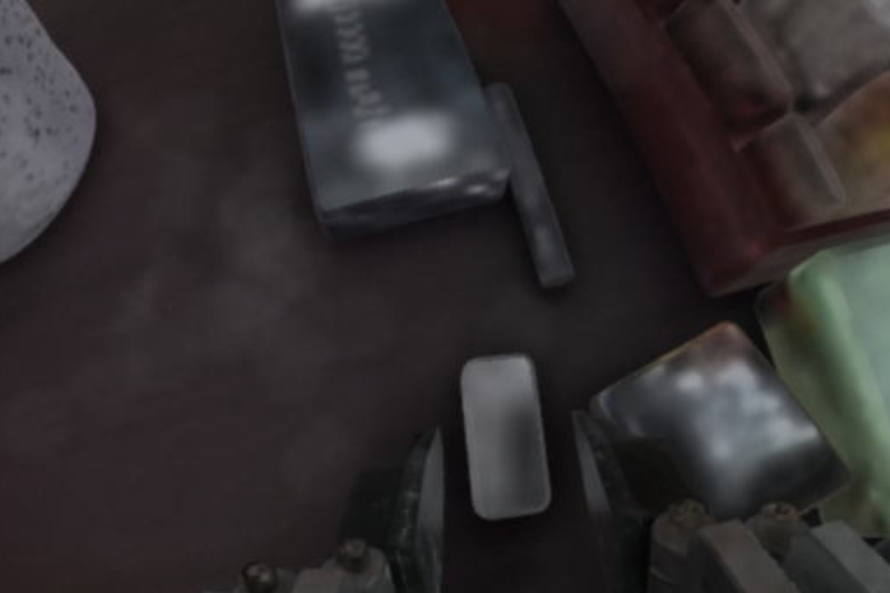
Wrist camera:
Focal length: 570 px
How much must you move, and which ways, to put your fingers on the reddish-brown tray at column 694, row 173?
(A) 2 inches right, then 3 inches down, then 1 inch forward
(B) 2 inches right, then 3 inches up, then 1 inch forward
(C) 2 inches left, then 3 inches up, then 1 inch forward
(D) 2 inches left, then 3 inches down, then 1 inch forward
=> B
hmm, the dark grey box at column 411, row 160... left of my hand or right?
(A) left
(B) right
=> A
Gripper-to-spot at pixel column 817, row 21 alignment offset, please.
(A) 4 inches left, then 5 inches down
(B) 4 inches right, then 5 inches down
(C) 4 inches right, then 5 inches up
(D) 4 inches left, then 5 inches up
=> C
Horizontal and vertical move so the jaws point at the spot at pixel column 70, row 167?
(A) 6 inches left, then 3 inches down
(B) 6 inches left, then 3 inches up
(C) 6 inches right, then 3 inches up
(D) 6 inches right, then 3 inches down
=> B
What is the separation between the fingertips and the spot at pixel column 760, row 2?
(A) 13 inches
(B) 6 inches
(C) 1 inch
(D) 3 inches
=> B
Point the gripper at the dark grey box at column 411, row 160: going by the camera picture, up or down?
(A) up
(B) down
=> A
